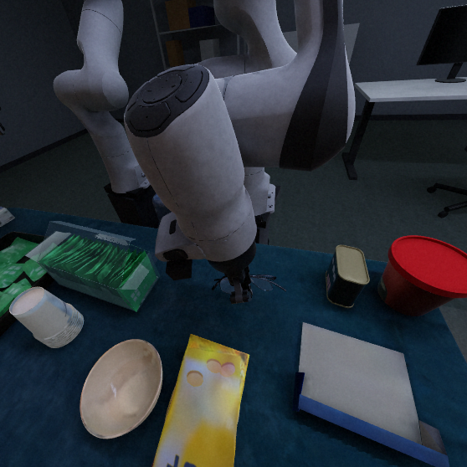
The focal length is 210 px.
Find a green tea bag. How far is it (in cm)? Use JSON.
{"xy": [7, 256], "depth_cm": 60.5}
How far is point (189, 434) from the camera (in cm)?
26.3
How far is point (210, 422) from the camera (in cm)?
27.0
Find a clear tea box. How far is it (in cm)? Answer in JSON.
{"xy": [101, 261], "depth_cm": 41.2}
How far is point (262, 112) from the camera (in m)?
0.186
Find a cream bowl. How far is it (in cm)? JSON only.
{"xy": [104, 398], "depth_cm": 33.2}
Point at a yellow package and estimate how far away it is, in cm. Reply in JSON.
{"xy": [215, 390], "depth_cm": 29.1}
